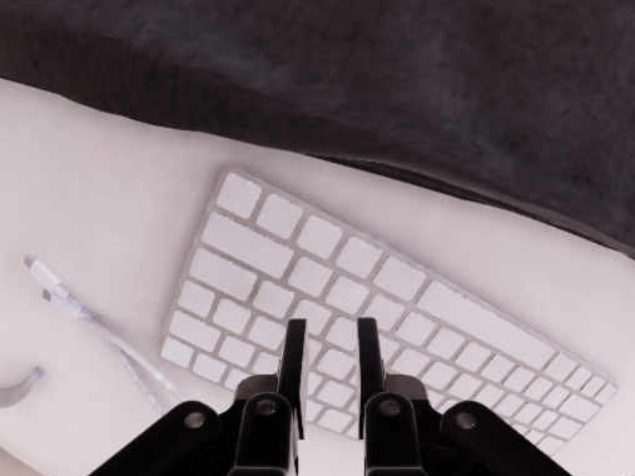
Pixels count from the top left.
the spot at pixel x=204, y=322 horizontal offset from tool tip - 6.4 cm to the left.
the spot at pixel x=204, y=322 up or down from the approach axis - Down.
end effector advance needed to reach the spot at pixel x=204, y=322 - 3.7 cm.
